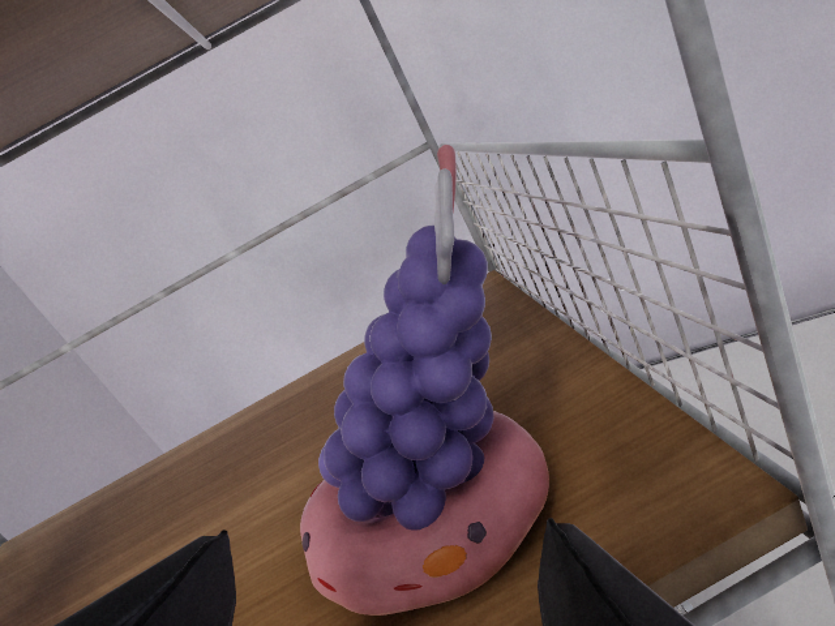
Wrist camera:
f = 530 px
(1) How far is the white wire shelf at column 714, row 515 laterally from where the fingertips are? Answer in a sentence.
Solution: The lateral move that lines the hand up with the white wire shelf at column 714, row 515 is 0.064 metres right.
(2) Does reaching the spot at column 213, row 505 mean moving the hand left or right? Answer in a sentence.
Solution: Relative to my fingers, the spot at column 213, row 505 is on my left.
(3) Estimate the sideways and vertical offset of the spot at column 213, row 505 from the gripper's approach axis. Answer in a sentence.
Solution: Aligning the claw with the spot at column 213, row 505 in the gripper's frame takes 0.074 metres left and 0.068 metres down.
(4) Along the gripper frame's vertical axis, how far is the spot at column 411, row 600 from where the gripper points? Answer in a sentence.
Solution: The TCP, moving up or down in gripper coordinates to center on the spot at column 411, row 600, needs to go 0.030 metres down.
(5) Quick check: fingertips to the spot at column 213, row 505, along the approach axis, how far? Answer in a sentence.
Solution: The forward offset of the spot at column 213, row 505 from the gripper's fingertips along the tool axis is 0.105 metres.
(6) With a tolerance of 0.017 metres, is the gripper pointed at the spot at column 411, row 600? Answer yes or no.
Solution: no
